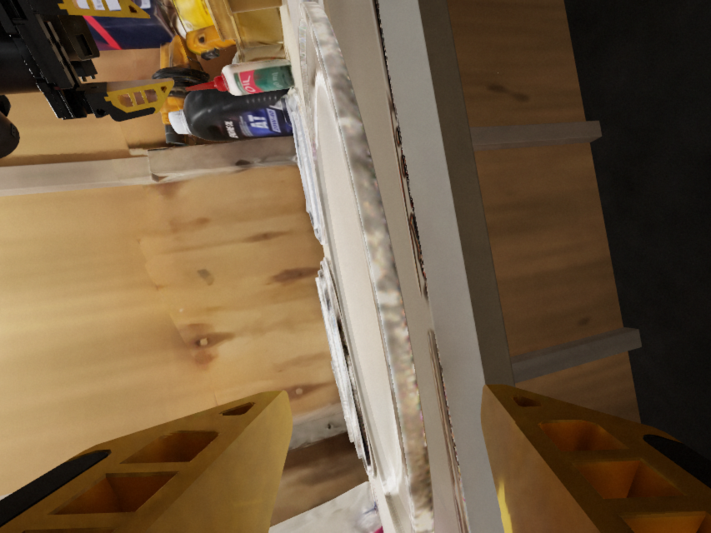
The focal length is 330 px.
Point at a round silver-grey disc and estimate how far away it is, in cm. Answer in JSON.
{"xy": [299, 151], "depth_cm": 70.0}
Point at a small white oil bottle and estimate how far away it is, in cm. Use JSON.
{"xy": [282, 72], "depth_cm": 53.7}
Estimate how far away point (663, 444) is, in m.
0.056
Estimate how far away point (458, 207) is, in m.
0.255
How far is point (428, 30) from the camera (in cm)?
25.7
